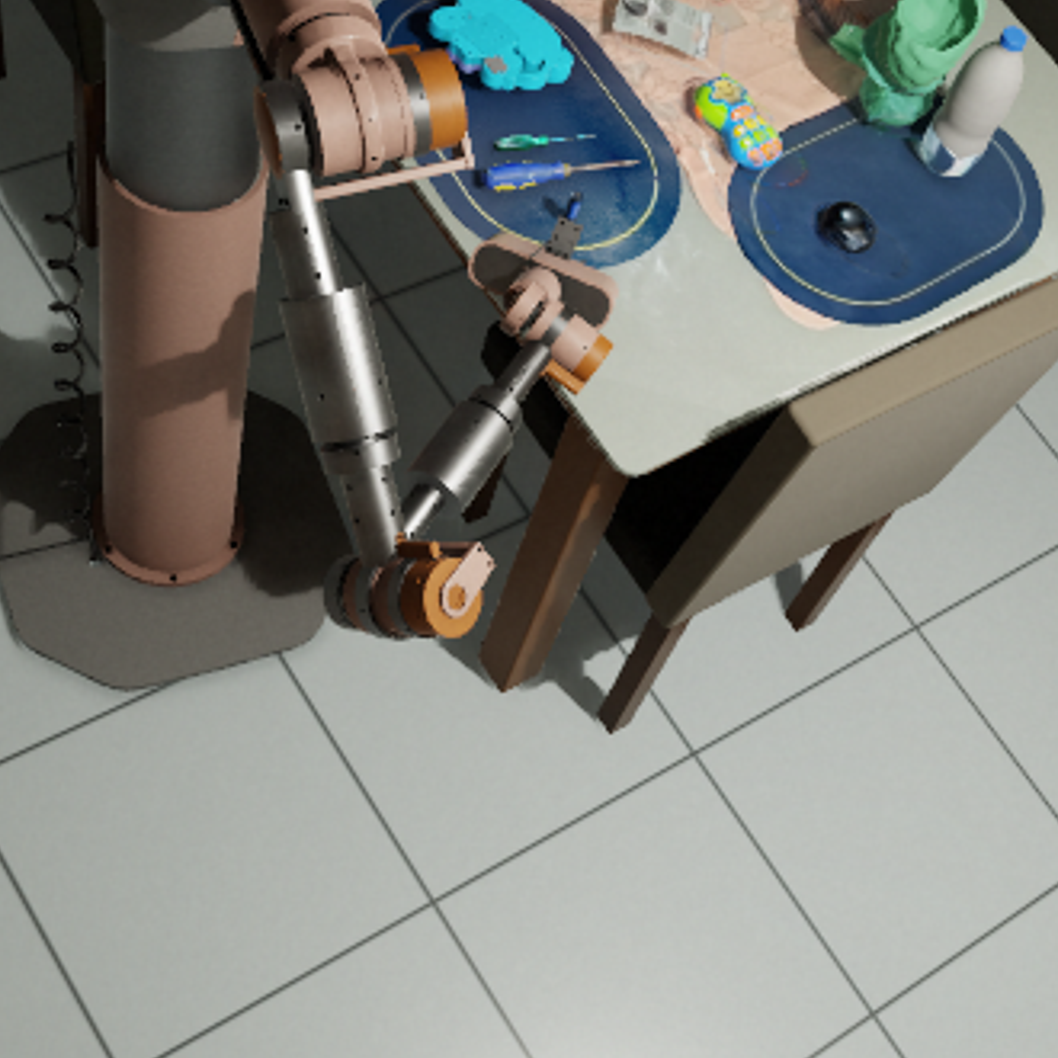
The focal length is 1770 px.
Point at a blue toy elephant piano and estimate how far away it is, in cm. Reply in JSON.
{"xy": [527, 52], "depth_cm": 207.9}
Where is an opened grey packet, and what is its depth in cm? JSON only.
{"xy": [681, 30], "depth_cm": 218.1}
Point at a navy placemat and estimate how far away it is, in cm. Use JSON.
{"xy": [812, 168], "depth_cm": 216.7}
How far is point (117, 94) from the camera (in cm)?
174.4
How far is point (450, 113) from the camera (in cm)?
134.2
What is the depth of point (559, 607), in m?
2.395
